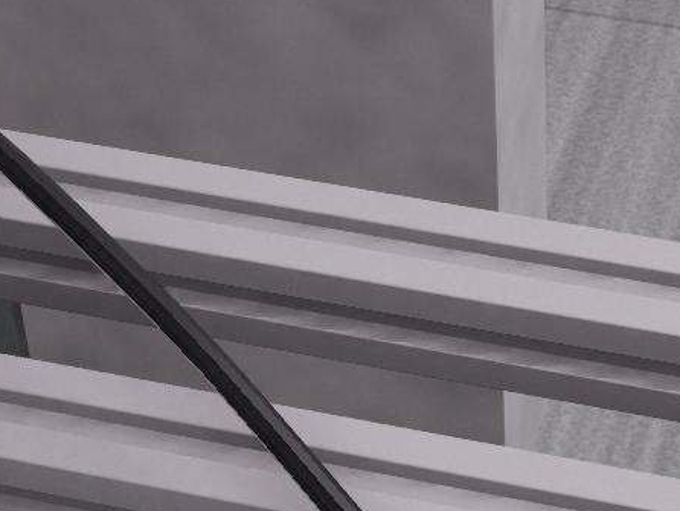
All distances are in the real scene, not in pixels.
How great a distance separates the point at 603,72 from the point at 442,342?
1186 millimetres

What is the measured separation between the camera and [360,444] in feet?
2.241

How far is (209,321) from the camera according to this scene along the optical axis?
0.746 m

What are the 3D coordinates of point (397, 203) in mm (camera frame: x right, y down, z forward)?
(14, -12, 737)

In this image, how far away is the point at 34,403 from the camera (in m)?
0.702

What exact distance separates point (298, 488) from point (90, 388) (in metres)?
0.058

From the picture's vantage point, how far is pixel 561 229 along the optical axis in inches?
28.66

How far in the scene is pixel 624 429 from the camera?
169.1 cm

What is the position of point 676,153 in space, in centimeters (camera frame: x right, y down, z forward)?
(20.2, -6.1, 184.6)

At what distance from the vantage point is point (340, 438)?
68.5 cm

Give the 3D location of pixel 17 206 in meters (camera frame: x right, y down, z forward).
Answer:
(-0.078, -0.012, 0.744)

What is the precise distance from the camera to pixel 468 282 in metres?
0.717

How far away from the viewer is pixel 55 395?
27.51 inches

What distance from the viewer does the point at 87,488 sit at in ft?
2.249
